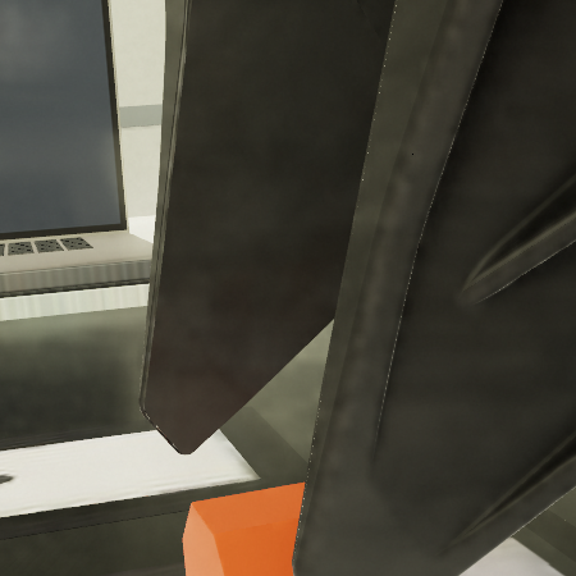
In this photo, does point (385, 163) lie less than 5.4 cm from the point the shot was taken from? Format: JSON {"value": false}
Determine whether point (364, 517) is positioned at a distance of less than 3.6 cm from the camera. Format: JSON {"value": false}
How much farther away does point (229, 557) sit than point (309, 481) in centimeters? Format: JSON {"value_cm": 2.3}
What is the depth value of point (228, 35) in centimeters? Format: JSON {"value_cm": 14.5}
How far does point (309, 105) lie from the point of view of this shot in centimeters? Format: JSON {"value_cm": 15.2}
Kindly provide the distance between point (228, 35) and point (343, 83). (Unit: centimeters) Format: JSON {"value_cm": 2.1}
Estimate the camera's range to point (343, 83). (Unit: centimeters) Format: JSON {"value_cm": 15.4}
